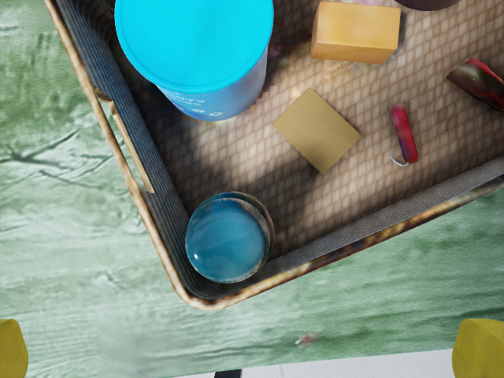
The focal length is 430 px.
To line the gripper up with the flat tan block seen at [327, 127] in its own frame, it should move 7.0 centimeters right and 4.6 centimeters down.
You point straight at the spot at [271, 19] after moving 1.5 centimeters right and 4.8 centimeters up.
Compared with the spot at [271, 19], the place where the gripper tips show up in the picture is lower.
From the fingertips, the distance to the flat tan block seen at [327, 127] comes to 30.5 centimeters.
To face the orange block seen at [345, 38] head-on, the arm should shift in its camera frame up.
